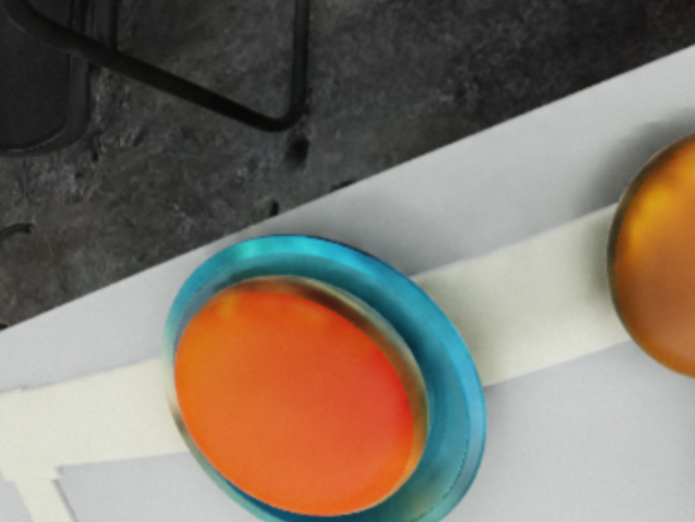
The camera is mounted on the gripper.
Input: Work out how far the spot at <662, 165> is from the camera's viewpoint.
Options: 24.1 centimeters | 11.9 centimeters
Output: 11.9 centimeters
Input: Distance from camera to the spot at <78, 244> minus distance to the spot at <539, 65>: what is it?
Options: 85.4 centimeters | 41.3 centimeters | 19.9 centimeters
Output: 41.3 centimeters
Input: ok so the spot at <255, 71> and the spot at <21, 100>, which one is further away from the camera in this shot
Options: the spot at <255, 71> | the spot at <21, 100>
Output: the spot at <255, 71>
